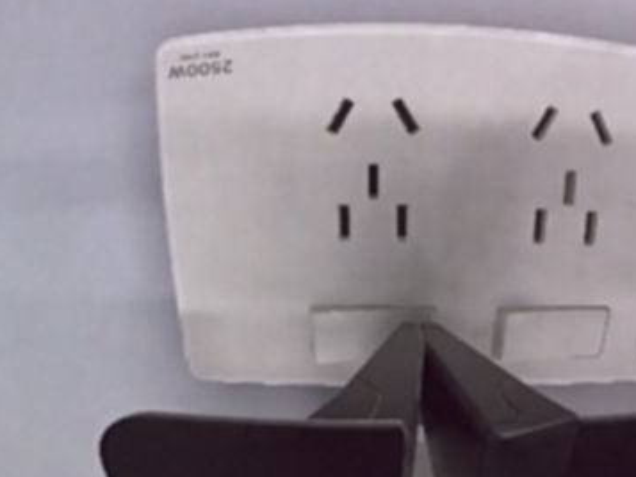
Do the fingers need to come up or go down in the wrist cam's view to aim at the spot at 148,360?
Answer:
down
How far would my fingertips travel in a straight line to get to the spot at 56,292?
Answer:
11.8 centimeters
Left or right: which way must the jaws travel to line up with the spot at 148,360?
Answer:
left
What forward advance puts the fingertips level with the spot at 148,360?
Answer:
2.8 centimeters
